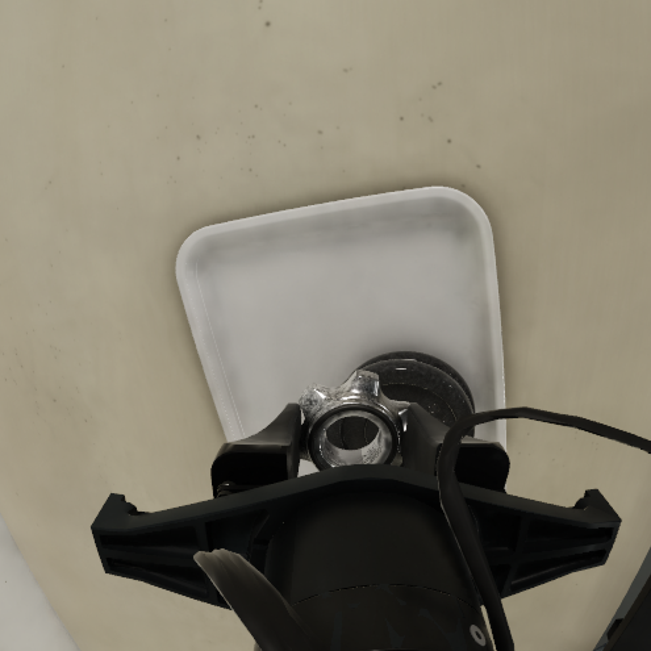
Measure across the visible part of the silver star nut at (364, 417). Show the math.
Actual size: about 4.4 cm
Edges: (303, 422), (407, 415)
Size in the image = sqrt((407 - 303)^2 + (422 - 415)^2) = 104 px
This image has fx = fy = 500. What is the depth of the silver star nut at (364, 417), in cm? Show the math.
Depth = focal length * actual size / size in the image = 500 * 4.4 / 104 = 21.2 cm
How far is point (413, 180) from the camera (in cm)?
27.7
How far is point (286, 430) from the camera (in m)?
0.180
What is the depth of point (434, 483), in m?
0.128
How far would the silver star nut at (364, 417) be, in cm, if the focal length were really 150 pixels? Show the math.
Depth = focal length * actual size / size in the image = 150 * 4.4 / 104 = 6.3 cm
